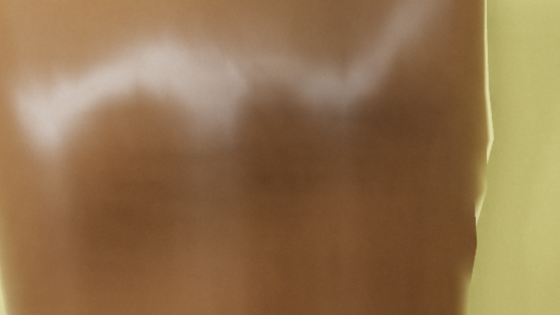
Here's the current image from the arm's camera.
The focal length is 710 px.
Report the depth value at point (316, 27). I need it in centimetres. Looks like 5.3 centimetres.
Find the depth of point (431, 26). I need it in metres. 0.053 metres or so.
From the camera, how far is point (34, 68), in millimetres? I'd estimate 53 millimetres.
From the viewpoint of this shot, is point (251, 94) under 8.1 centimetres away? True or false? true
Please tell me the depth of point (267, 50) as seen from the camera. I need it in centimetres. Depth: 5.2 centimetres.
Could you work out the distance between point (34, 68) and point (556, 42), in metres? I get 0.057 metres.
